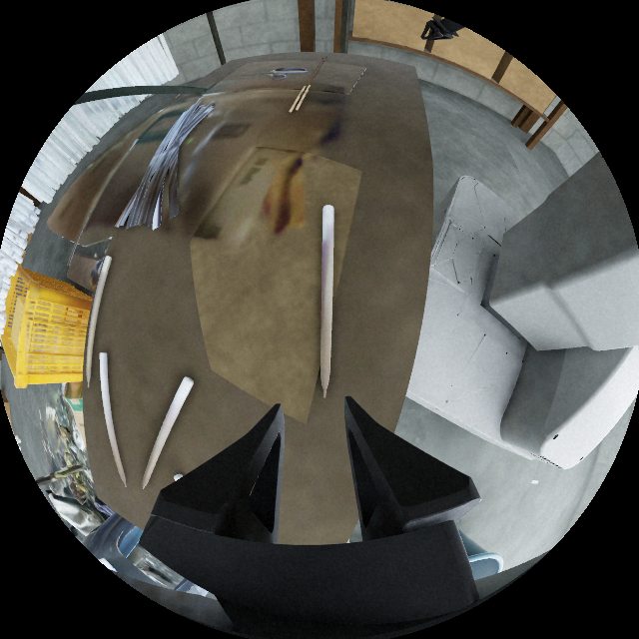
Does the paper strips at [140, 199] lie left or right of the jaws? Going by the photo, left.
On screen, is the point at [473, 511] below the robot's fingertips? Yes.
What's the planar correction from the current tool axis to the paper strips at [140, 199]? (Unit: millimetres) Go 275 millimetres to the left and 172 millimetres up.
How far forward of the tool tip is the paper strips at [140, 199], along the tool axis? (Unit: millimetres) Roughly 216 millimetres.
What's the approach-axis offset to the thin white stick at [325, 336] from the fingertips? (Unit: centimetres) Approx. 9.8 centimetres.
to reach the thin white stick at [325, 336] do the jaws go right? yes
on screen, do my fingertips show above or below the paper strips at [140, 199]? In the shot, the fingertips are below the paper strips at [140, 199].
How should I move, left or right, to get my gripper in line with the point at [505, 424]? From what I can see, right.
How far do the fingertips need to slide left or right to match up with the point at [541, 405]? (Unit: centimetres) 34.8 centimetres to the right or so.
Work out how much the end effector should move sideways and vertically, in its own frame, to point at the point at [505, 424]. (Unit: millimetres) In the gripper's own frame, pointing the fingers straight at the point at [505, 424] calls for a shift of 330 millimetres to the right and 186 millimetres down.
